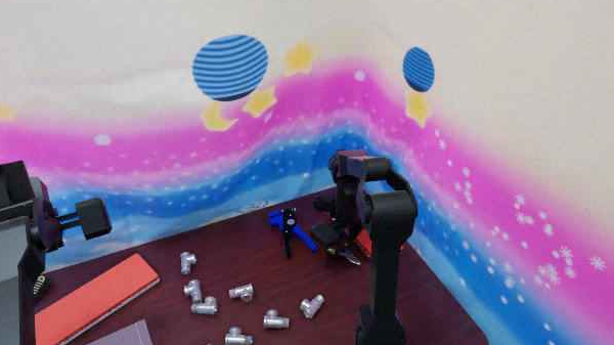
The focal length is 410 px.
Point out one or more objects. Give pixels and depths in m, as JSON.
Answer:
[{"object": "blue black wire stripper", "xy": [286, 216], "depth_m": 1.127}, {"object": "silver pipe fitting", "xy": [209, 309], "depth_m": 0.902}, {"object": "red-orange case", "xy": [48, 320], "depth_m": 0.883}]

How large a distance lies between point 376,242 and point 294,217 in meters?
0.51

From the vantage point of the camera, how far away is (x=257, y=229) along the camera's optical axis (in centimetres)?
111.7

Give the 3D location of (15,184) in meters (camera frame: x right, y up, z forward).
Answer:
(-0.372, -0.016, 0.529)

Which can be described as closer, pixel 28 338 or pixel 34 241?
pixel 28 338

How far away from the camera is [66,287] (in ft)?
3.20

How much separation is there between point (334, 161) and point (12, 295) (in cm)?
58.0

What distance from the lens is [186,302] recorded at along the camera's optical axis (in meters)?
0.94

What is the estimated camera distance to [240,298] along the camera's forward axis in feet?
3.11

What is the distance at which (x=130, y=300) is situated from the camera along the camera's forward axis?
0.94m

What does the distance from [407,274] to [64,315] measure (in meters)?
0.78

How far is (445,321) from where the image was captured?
899mm

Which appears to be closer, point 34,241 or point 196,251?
point 34,241

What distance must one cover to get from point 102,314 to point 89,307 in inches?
1.40

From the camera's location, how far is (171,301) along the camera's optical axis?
3.095ft

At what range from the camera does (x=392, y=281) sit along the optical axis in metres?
0.67

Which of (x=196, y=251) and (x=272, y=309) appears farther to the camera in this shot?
(x=196, y=251)

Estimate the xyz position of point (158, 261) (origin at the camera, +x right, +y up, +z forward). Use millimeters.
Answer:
(-373, -224, 1034)
